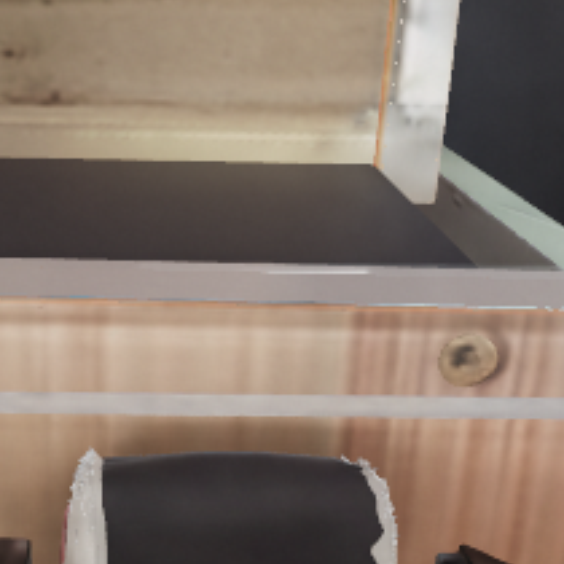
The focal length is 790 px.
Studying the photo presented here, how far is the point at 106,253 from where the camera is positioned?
117 mm

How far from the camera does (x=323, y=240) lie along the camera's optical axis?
0.129m

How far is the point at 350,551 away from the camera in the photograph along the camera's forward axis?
0.290 ft

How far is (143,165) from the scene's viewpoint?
0.163 m

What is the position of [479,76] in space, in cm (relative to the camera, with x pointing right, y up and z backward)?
(14.9, 16.1, -62.8)

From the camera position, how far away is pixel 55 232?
123 millimetres

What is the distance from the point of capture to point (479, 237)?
17.8 centimetres

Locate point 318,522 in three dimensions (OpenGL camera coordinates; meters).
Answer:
(0.003, -0.024, -0.088)

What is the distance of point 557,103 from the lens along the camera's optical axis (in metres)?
0.647

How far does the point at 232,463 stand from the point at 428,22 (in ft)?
0.358

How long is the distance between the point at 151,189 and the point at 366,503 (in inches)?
3.02

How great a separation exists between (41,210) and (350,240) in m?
0.052

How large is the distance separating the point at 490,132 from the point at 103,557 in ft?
2.008

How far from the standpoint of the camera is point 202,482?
0.285ft

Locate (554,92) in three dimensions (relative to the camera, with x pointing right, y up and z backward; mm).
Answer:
(207, 150, -643)

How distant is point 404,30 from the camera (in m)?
0.163
